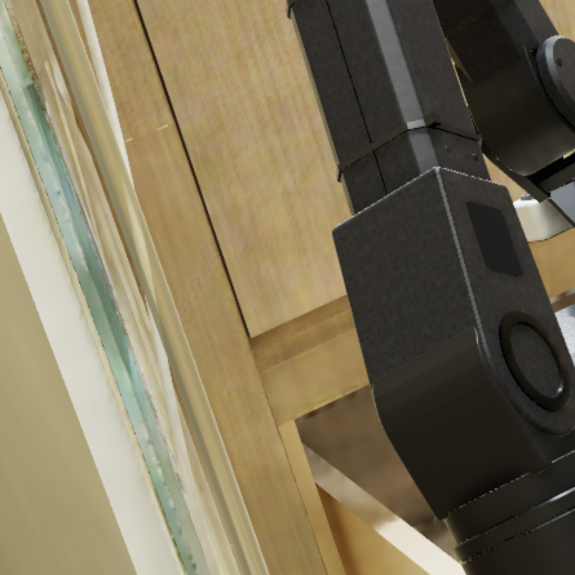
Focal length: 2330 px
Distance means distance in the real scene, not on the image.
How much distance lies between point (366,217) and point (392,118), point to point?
Just about 0.05 m.
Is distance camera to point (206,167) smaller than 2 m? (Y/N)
Y.
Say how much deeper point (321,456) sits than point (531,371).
The gap is 0.69 m.
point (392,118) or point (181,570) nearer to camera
Point (392,118) is in front.
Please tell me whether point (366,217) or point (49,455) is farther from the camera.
Point (49,455), I'd say.
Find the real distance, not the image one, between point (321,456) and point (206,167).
That's roughly 0.32 m.
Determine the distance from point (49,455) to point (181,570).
Around 0.15 m.
